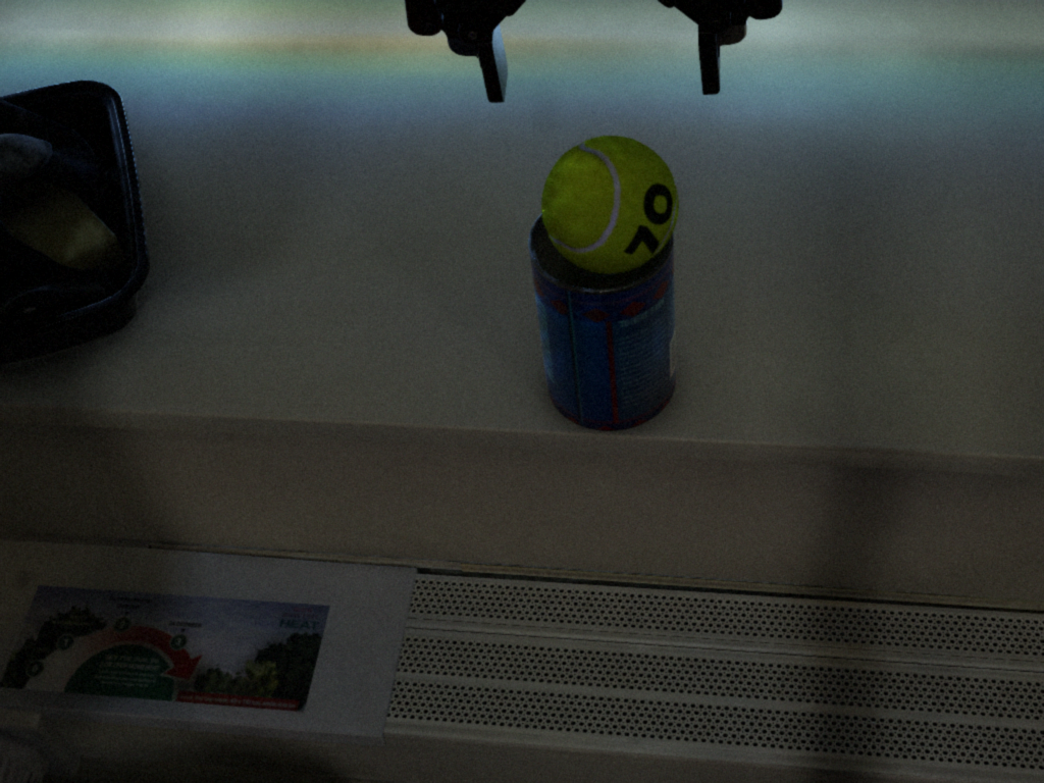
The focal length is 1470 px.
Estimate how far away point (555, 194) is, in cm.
69.8
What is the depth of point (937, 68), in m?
0.975
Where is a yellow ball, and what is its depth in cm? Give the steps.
Location: (591, 220)
Edge pixels: (550, 240), (669, 169)
Apparent size = √((669 - 550)² + (240 - 169)²) = 139 px
Actual size ≈ 6.6 cm
Distance = focal length · actual size / apparent size = 1470 · 6.6 / 139 = 69.8 cm
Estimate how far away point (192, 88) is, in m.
1.038
